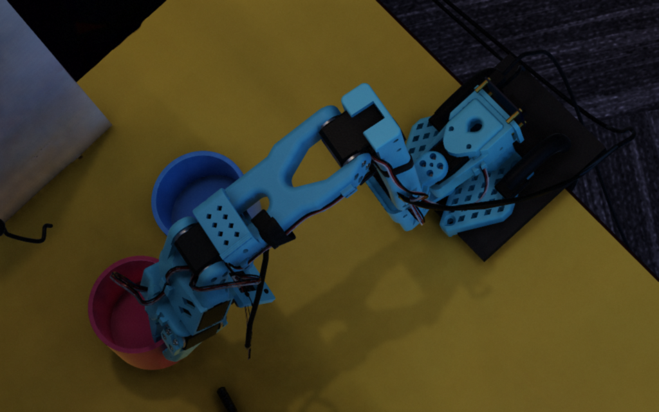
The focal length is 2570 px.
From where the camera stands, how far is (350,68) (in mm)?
2163

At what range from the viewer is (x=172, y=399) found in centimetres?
210.4

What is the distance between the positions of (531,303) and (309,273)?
18.6 cm

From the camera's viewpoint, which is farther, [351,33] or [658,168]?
[658,168]

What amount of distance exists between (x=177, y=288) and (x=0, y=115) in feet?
0.718

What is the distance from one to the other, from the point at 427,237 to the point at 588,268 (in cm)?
13.5

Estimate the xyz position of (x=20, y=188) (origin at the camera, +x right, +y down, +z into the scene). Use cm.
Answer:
(-25.8, -1.5, 215.0)

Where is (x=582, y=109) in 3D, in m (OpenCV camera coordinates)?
(0.228, -0.087, 2.312)

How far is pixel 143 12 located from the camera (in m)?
2.214

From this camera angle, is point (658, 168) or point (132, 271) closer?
point (132, 271)

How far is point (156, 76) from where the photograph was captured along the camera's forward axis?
2193 millimetres

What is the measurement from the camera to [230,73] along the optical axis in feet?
7.158

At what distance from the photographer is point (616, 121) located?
113.62 inches

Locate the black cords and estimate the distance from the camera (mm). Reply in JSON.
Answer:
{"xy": [495, 55], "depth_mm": 2269}

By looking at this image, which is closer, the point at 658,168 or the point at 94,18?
the point at 94,18

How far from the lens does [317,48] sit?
217.4 centimetres

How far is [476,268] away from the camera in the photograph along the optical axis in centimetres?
209.0

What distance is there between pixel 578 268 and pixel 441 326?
0.394 feet
